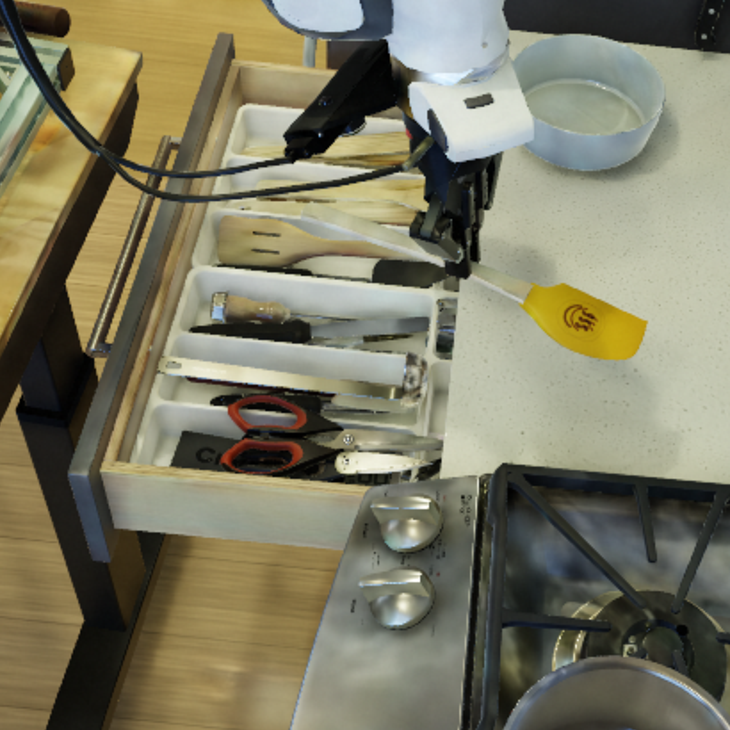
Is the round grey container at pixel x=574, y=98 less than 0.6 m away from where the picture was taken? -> nope
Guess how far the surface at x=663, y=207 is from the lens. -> 1.35 m
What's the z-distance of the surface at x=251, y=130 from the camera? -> 1.63 m
